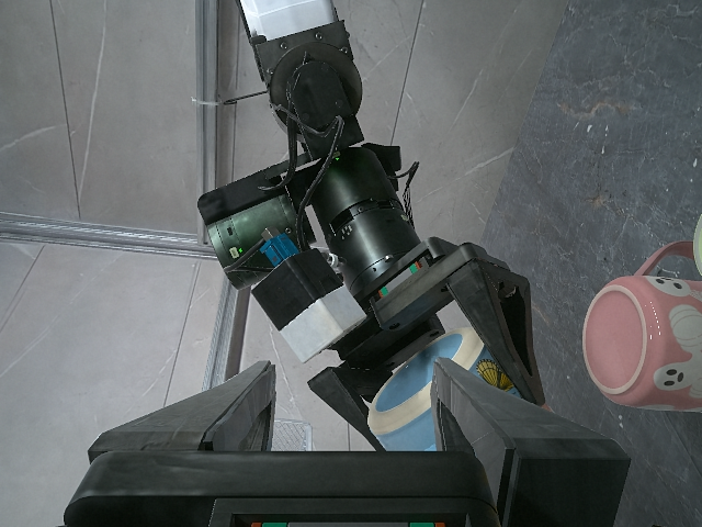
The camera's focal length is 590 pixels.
Projected onto the approach axis, the distance from the fingertips to the spot at column 291, row 57 comes to 23 cm.
Between the spot at column 679, row 276 and the spot at column 409, row 339, my fingertips are closest to the spot at column 409, row 339.
The in-plane displacement between the gripper axis and the spot at column 291, row 57 amounts to 4 cm to the left and 8 cm up.
